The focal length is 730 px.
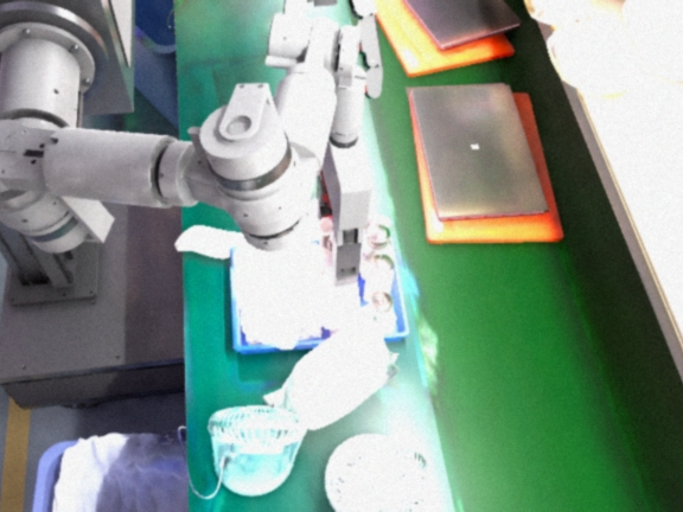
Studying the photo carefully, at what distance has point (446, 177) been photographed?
146.3 cm

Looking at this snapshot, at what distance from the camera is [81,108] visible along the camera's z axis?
99.5 centimetres

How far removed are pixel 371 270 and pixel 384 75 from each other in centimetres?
58.7

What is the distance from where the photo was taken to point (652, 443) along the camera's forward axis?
3.991ft

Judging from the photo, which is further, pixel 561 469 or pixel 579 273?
pixel 579 273

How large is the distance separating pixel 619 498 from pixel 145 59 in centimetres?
186.3

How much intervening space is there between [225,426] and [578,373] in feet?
2.043

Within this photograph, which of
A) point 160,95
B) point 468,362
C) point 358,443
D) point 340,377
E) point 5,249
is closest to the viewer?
point 340,377

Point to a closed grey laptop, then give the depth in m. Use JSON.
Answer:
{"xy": [461, 164], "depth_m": 1.482}

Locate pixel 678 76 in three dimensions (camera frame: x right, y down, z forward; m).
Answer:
(0.466, -0.248, 1.000)

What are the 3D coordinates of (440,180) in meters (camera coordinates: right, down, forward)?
(0.197, -0.150, 1.457)

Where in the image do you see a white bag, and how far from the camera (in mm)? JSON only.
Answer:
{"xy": [350, 353], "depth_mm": 1096}

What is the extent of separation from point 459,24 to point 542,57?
8.26 inches

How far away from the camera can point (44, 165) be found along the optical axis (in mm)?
750

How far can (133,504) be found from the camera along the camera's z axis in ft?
5.600

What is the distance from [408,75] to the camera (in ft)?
5.421

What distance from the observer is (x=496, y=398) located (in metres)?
1.249

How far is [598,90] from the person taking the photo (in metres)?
0.979

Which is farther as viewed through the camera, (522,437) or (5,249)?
(5,249)
